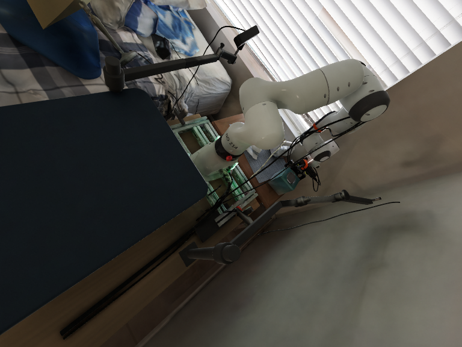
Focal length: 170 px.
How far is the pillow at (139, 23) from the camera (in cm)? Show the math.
Physical span ≈ 16.9 cm
Edges: (134, 32), (150, 8)
Span in the image = √((150 - 134)² + (32 - 8)²) = 29 px
Depth = focal length · physical span / span in the image = 170 · 16.9 / 29 = 99.1 cm
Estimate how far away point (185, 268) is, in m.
0.630
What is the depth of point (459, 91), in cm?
69.7
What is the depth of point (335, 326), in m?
0.475
